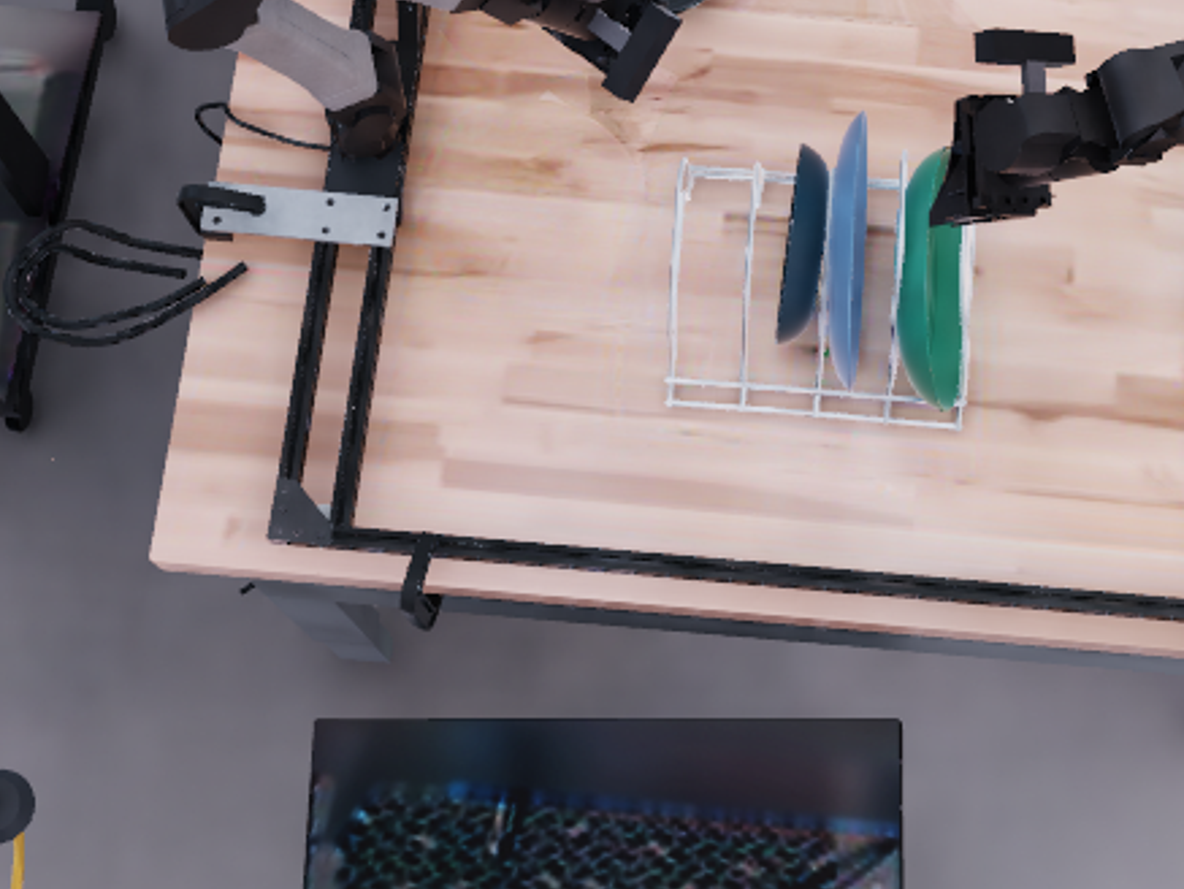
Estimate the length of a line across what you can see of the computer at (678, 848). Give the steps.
Actual size ≈ 60.4 cm
Edges: (306, 848), (901, 848)
Size in pixels = 901 − 306 = 595 px
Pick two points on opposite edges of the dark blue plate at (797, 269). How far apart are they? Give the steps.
Actual size ≈ 17.8 cm
Edges: (793, 340), (816, 151)
Size in pixels = √((816 − 793)² + (340 − 151)²) = 190 px
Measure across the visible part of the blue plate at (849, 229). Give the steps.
Actual size ≈ 23.6 cm
Edges: (841, 381), (852, 122)
Size in pixels = √((852 − 841)² + (381 − 122)²) = 259 px
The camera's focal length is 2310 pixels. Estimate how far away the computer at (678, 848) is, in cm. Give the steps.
Distance from the camera = focal length × actual size ÷ size in pixels = 2310 × 60.4 ÷ 595 = 234.5 cm
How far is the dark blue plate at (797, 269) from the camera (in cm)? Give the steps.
Distance from the camera = focal length × actual size ÷ size in pixels = 2310 × 17.8 ÷ 190 = 216.4 cm
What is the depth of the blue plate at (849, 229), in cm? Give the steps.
Distance from the camera = focal length × actual size ÷ size in pixels = 2310 × 23.6 ÷ 259 = 210.5 cm
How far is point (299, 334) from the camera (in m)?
2.253
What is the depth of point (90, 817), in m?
2.889
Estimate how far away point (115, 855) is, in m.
2.877
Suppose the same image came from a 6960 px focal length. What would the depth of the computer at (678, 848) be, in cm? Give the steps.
Distance from the camera = focal length × actual size ÷ size in pixels = 6960 × 60.4 ÷ 595 = 706.5 cm
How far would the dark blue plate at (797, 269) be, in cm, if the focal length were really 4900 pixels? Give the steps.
Distance from the camera = focal length × actual size ÷ size in pixels = 4900 × 17.8 ÷ 190 = 459.1 cm
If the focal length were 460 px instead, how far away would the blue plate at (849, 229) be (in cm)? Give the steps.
Distance from the camera = focal length × actual size ÷ size in pixels = 460 × 23.6 ÷ 259 = 41.9 cm
